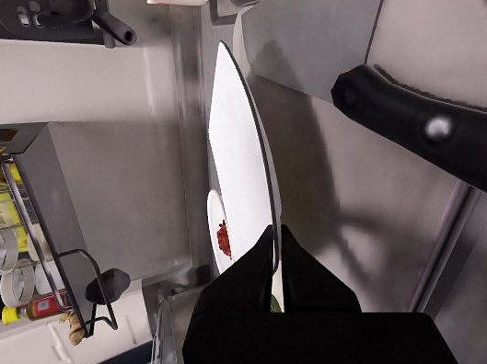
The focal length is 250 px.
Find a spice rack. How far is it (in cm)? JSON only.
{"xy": [53, 204], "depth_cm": 42.1}
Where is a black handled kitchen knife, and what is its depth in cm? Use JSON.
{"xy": [313, 54], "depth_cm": 15.5}
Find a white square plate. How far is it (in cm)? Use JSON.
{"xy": [238, 119], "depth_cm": 22.8}
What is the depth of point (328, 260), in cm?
17.4
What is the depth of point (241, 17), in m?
0.245
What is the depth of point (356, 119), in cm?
11.6
